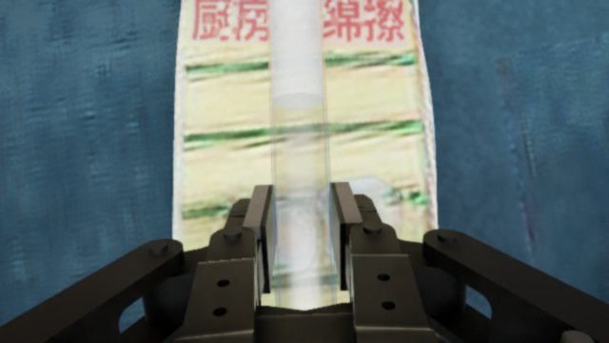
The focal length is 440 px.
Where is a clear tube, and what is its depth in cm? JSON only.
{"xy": [292, 44], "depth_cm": 14.7}
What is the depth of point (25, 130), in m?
0.257
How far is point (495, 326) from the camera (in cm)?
9.4
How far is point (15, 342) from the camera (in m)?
0.079
